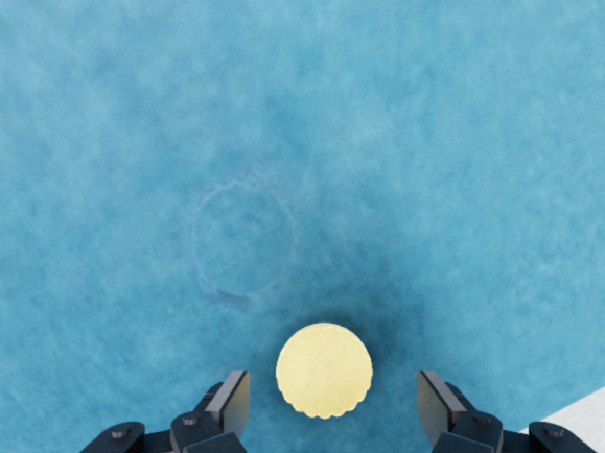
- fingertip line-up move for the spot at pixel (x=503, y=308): right 9.6 cm, then up 2.9 cm
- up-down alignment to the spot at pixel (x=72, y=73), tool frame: up 15.3 cm
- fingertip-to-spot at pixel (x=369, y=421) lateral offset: right 2.2 cm
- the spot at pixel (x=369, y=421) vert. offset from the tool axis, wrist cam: down 3.8 cm
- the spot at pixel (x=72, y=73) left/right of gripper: left
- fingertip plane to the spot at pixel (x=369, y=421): 4.4 cm
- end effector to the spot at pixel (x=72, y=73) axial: 1.5 cm
